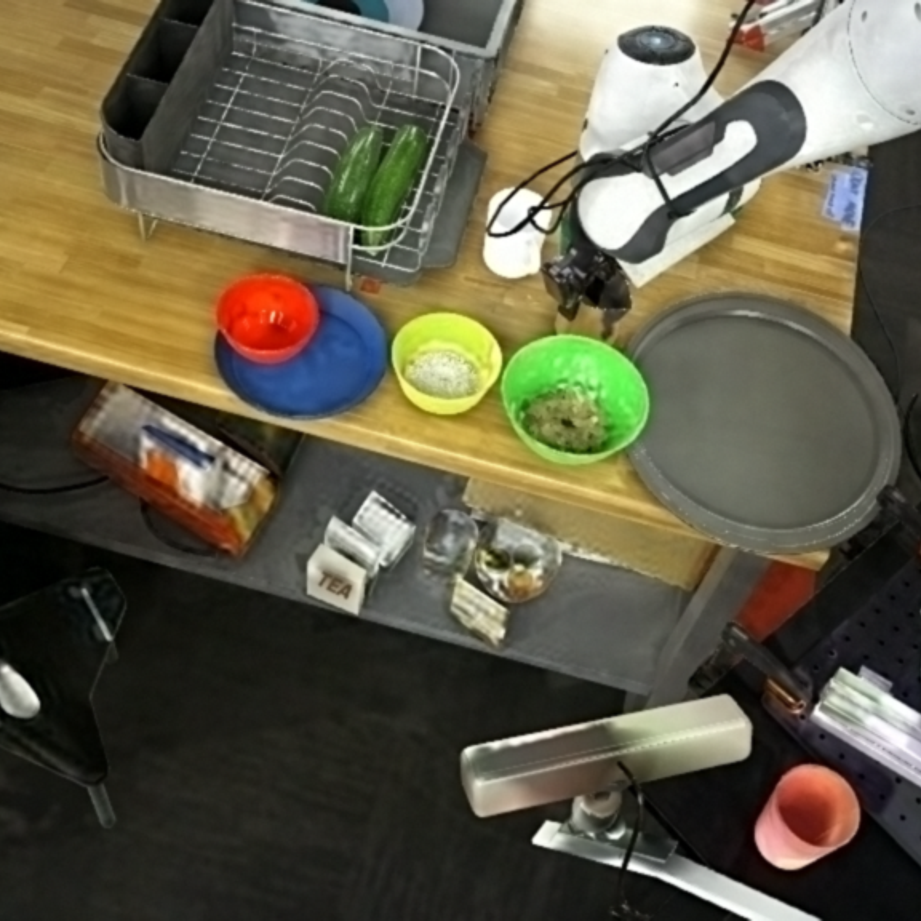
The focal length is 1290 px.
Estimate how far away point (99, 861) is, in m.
1.83
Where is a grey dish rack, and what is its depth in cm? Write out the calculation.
Pixel: (251, 163)
Opposite edges: (103, 99), (479, 188)
Size in the image = √((479 - 103)² + (188 - 99)²) = 386 px
Real size ≈ 44.4 cm
Distance from the camera = focal length · real size / size in the image = 1290 · 44.4 / 386 = 148.4 cm
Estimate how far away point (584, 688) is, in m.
2.08
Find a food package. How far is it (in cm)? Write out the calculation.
Pixel: (135, 429)
Opposite edges: (88, 409), (264, 522)
Size in the image = √((264 - 88)² + (522 - 409)²) = 209 px
Real size ≈ 32.8 cm
Distance from the camera = focal length · real size / size in the image = 1290 · 32.8 / 209 = 202.4 cm
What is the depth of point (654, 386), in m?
1.46
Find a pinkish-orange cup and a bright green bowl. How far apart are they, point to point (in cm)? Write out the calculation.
Pinkish-orange cup: at (829, 803), depth ≈ 116.2 cm
Bright green bowl: at (563, 355), depth ≈ 141.3 cm
Gap in the image plane ≈ 48.2 cm
Depth gap = 141.3 - 116.2 = 25.1 cm
Distance = √(gap in the image plane² + depth gap²) = √(48.2² + 25.1²) = 54.3 cm
